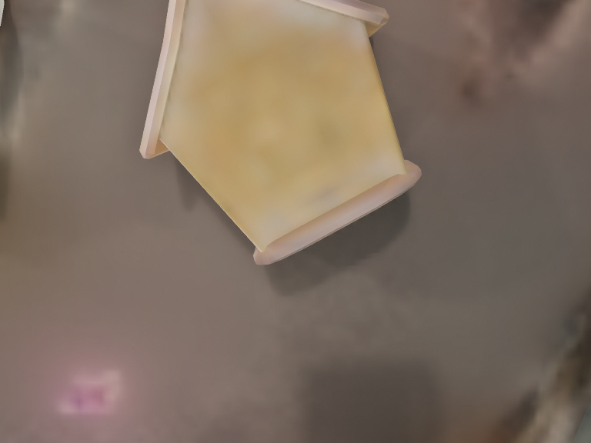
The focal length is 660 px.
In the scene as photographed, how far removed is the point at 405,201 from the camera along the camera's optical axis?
0.708 ft

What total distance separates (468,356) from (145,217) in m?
0.119

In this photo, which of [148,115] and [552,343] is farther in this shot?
[552,343]

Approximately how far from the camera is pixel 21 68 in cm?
20.5

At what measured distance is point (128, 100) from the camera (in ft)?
0.681

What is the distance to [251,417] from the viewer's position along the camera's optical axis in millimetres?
232

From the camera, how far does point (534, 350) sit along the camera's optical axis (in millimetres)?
228

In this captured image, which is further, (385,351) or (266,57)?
(385,351)

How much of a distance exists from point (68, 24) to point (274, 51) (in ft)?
0.252

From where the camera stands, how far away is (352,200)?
0.560 feet

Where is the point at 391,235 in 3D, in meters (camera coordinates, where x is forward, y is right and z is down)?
(0.218, 0.032, 0.005)

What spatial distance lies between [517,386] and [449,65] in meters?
0.113

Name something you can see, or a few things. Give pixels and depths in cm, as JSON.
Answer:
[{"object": "house", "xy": [294, 167], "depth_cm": 17.0}]

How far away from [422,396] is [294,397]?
4.5cm

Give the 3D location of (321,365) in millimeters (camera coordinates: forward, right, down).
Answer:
(228, 9, 50)

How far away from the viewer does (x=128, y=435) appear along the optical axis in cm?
23.3

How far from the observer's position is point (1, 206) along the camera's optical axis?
0.214m
